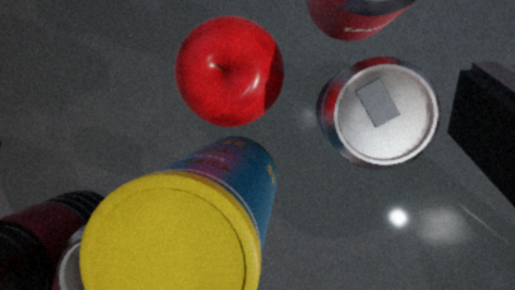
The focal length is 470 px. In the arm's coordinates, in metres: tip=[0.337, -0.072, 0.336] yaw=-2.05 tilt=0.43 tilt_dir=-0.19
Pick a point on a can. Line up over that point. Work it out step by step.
Can: pixel (375, 116)
Going straight down, the gripper lands at: (278, 101)
Offset right in the image: about 0.054 m
Offset up in the image: about -0.009 m
Image right, in the arm's axes = (cos(yaw), sin(yaw)) = (cos(-2.05), sin(-2.05)) = (-0.461, -0.887)
Image up, in the arm's axes = (-sin(yaw), cos(yaw)) = (0.887, -0.461)
Move = offset right * image right + offset up * image up = 0.054 * (-0.461, -0.887) + (-0.009) * (0.887, -0.461) = (-0.033, -0.044) m
Target = tip + move = (0.337, -0.072) + (-0.033, -0.044) = (0.304, -0.116) m
Distance to move = sqrt((-0.033)^2 + (-0.044)^2) = 0.055 m
Lined up already (within 0.02 m)? 0.055 >= 0.02, so no
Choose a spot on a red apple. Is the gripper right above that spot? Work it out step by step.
Red apple: pixel (234, 75)
Going straight down, the gripper lands at: (278, 101)
Offset right in the image: about -0.024 m
Offset up in the image: about 0.018 m
Image right, in the arm's axes = (cos(yaw), sin(yaw)) = (cos(-2.05), sin(-2.05)) = (-0.461, -0.887)
Image up, in the arm's axes = (-sin(yaw), cos(yaw)) = (0.887, -0.461)
Move = offset right * image right + offset up * image up = -0.024 * (-0.461, -0.887) + 0.018 * (0.887, -0.461) = (0.027, 0.013) m
Target = tip + move = (0.337, -0.072) + (0.027, 0.013) = (0.364, -0.059) m
Distance to move = sqrt(0.027^2 + 0.013^2) = 0.030 m
Lined up (within 0.02 m)? 0.030 >= 0.02, so no
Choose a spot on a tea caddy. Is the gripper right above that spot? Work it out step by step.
Tea caddy: pixel (192, 271)
Going straight down, the gripper lands at: (278, 101)
Offset right in the image: about -0.026 m
Offset up in the image: about -0.061 m
Image right, in the arm's axes = (cos(yaw), sin(yaw)) = (cos(-2.05), sin(-2.05)) = (-0.461, -0.887)
Image up, in the arm's axes = (-sin(yaw), cos(yaw)) = (0.887, -0.461)
Move = offset right * image right + offset up * image up = -0.026 * (-0.461, -0.887) + (-0.061) * (0.887, -0.461) = (-0.042, 0.051) m
Target = tip + move = (0.337, -0.072) + (-0.042, 0.051) = (0.295, -0.021) m
Distance to move = sqrt((-0.042)^2 + 0.051^2) = 0.066 m
Lined up (within 0.02 m)? 0.066 >= 0.02, so no
